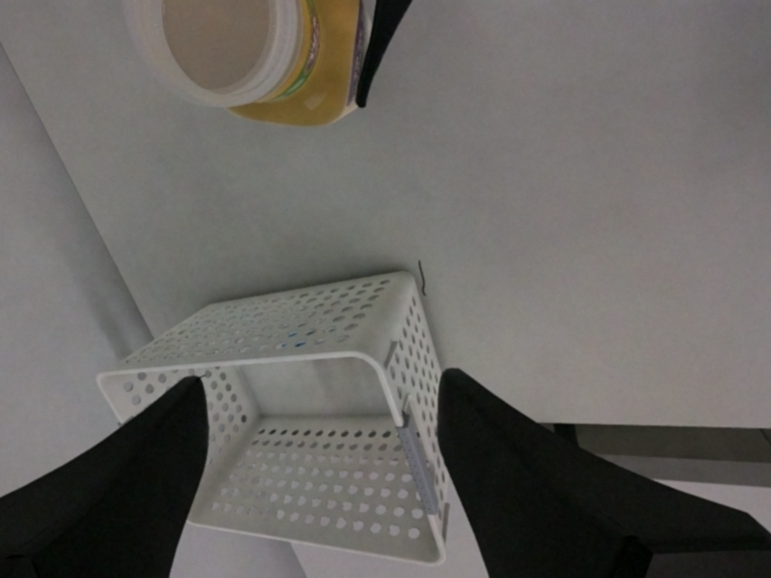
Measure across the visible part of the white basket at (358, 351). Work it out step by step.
Real span: about 21.1 cm
Edges: (254, 297), (297, 542)
Apparent span = sqrt((297 - 254)^2 + (542 - 297)^2) = 249 px
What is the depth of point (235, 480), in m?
0.420
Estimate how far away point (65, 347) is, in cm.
42.4
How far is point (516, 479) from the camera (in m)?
0.073
